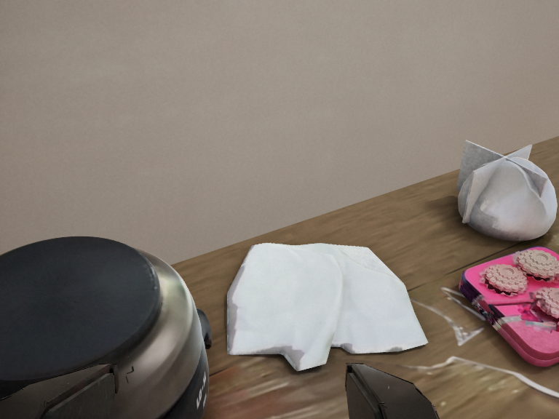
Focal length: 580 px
Estimate the extra distance from the camera to the spot at pixel 535,22 compared with the spot at pixel 173,209.

Around 7.8 in.

Estimate the extra distance from the camera to the spot at pixel 502,117 compared with the white crumpled tissue at pixel 295,325.

Around 26.7 in.

Which is closer to where the photo was taken from, the beige molded flower at pixel 538,259 or the spot at pixel 28,3?

The beige molded flower at pixel 538,259.

How far does the camera sit from the spot at pixel 17,232?

Around 26.5 in.

Is the spot at pixel 196,152 in excess of 40 in from the lens?

No.

